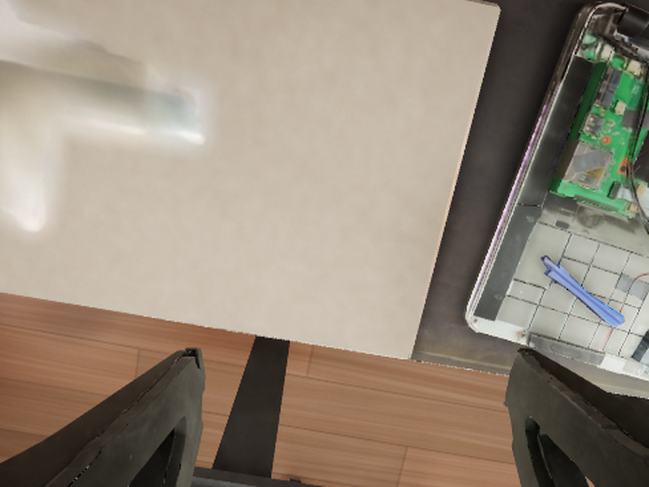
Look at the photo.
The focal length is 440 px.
Estimate how far from the lens the surface at (269, 164) is. Give it in cm. A rough figure will do. Reply in plain English.
Answer: 30 cm from the camera.
Where along the depth axis is the blue plastic spudger at (581, 294), counting from the camera in cm? A rough figure will do. Reply in plain English.
Answer: The depth is 33 cm.
Camera-wise, the surface at (252, 382) or the surface at (444, 116), which is closer? Reply in plain English.
Answer: Should be the surface at (444, 116).
Say the depth of the surface at (361, 415). Give it in cm. A rough figure will do. Reply in plain English.
Answer: It's roughly 120 cm from the lens.
quick q: the surface at (584, 216) under 14 cm from the cam? Write 1 for yes and 0 for no.
Answer: 0
Tell me if the surface at (342, 473) is beyond 90 cm from the camera. Write 1 for yes and 0 for no.
Answer: 1
How far is the surface at (144, 245) from where the picture was taken in cm? A rough figure will do. Reply in plain English.
Answer: Maybe 31 cm.
